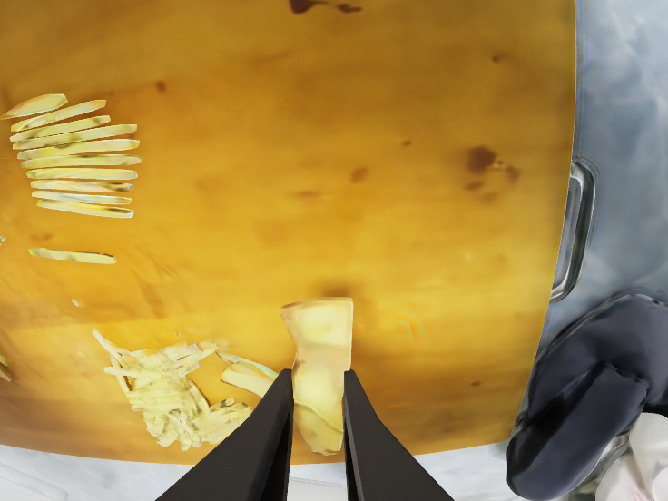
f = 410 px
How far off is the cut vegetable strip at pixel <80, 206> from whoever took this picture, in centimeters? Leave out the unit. 17.2
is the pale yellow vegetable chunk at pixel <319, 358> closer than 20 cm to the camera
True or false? true
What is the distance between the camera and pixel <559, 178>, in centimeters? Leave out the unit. 16.8
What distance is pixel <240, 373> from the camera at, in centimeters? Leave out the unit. 22.3
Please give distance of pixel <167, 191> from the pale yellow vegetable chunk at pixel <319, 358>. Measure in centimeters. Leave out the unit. 10.5
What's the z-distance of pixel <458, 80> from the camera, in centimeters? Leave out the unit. 14.8
